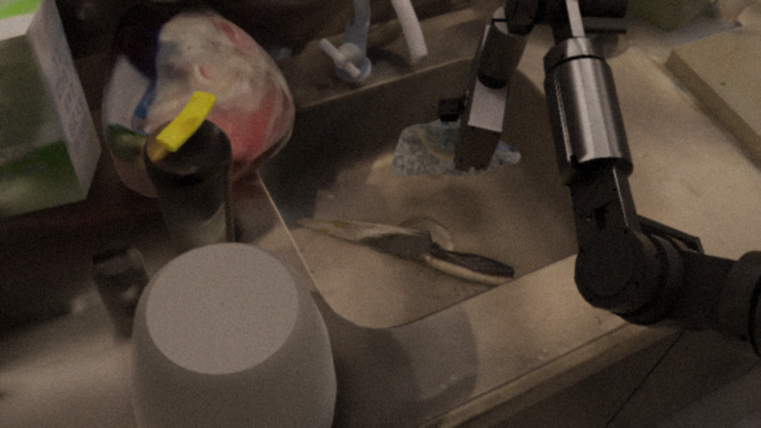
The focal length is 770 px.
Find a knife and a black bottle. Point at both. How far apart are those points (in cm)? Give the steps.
Knife: at (380, 233), depth: about 112.7 cm
Black bottle: at (176, 147), depth: about 73.9 cm
Gap in the image plane: about 21.5 cm
Depth gap = 112.7 - 73.9 = 38.8 cm
Distance = sqrt(gap in the image plane^2 + depth gap^2) = sqrt(21.5^2 + 38.8^2) = 44.4 cm
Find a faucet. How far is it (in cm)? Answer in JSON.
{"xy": [352, 64], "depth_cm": 101.9}
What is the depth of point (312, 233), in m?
1.12
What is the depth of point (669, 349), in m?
1.17
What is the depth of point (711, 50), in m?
1.15
